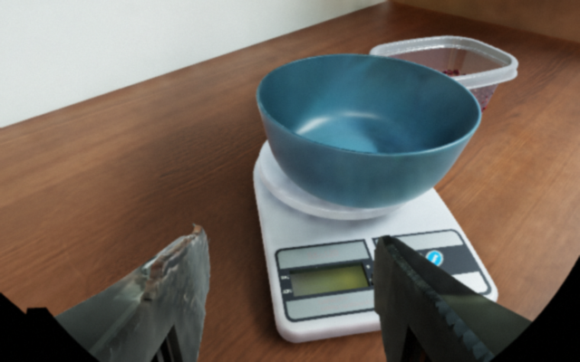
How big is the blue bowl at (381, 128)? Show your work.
True size ≈ 15.0 cm
Edges: (264, 131), (475, 131)
Size in the image = 475 - 264 = 211 px
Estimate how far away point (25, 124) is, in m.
0.455
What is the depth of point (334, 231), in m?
0.299
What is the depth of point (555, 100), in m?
0.537
